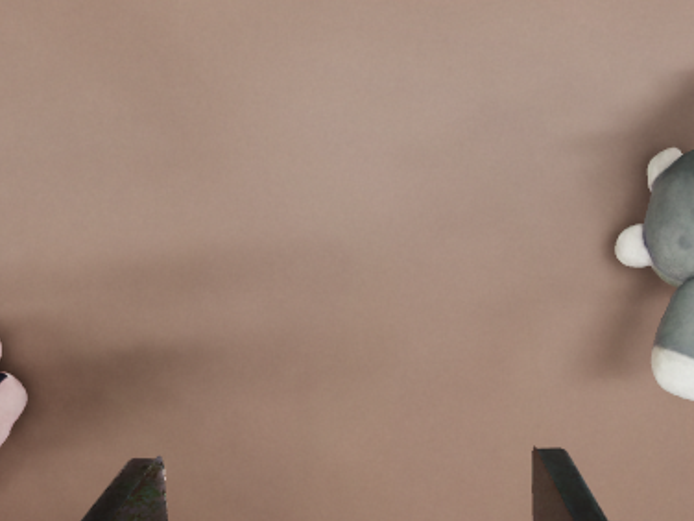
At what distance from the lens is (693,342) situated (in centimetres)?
47.6

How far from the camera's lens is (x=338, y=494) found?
601 millimetres

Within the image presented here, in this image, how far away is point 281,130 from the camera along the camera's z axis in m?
0.559

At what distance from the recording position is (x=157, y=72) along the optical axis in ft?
1.814

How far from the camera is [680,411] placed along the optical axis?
1.950ft

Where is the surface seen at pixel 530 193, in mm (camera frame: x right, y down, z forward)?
(167, -62, 568)

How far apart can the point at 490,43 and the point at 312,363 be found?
326 mm

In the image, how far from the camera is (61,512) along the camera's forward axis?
60.0cm

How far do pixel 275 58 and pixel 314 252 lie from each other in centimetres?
17.2

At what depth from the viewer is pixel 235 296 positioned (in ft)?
1.894

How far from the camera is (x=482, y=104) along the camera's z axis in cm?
55.8

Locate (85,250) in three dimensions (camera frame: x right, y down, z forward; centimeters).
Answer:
(-22.6, -1.0, 57.1)

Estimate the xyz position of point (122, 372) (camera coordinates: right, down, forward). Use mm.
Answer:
(-198, 98, 585)

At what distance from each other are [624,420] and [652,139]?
10.33 inches

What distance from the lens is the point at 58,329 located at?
0.580 m
